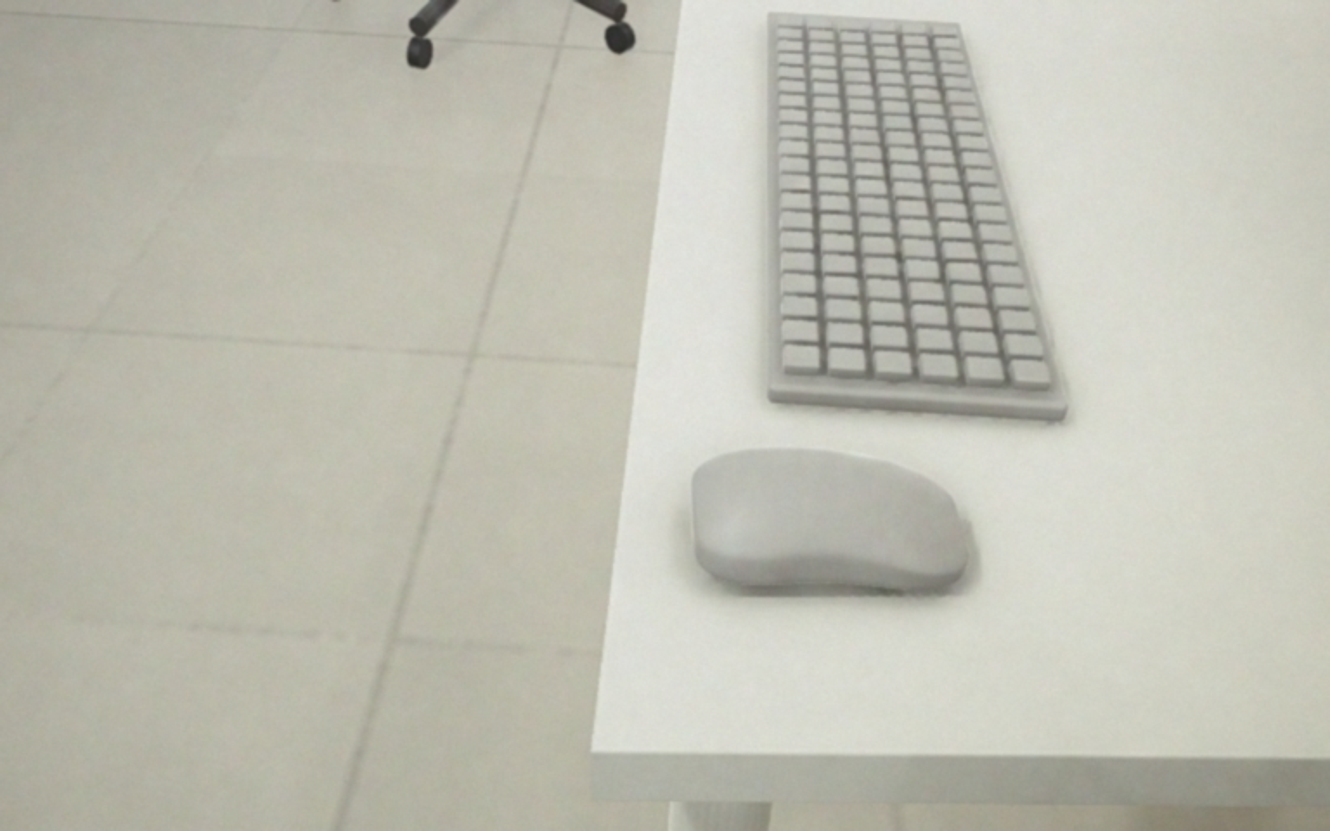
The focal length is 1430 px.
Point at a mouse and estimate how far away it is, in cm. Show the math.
Pixel: (794, 506)
Endpoints: (689, 513), (961, 521)
Size in pixels = √((961 − 689)² + (521 − 513)²) = 272 px
True size ≈ 9.9 cm
Depth = focal length × true size ÷ size in pixels = 1430 × 9.9 ÷ 272 = 52.0 cm
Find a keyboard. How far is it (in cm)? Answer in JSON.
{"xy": [934, 272], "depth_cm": 65.2}
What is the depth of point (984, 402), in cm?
58.7
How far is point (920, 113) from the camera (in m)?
0.786
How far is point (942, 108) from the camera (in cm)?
80.6
